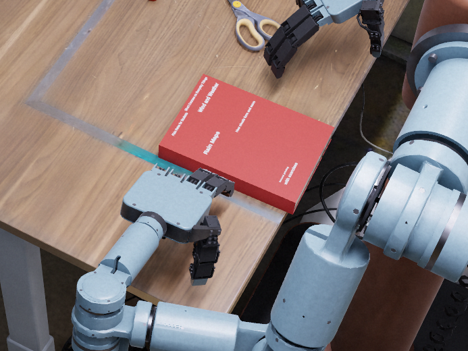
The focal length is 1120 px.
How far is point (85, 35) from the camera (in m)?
1.935
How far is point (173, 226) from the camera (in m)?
1.520
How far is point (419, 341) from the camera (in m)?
2.321
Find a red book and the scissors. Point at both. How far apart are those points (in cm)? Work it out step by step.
Red book: at (259, 131), depth ≈ 180.2 cm
Scissors: at (236, 5), depth ≈ 198.2 cm
Gap across the image ≈ 23.6 cm
Depth gap = 198.2 − 180.2 = 18.0 cm
Distance = √(gap across the image² + depth gap²) = √(23.6² + 18.0²) = 29.7 cm
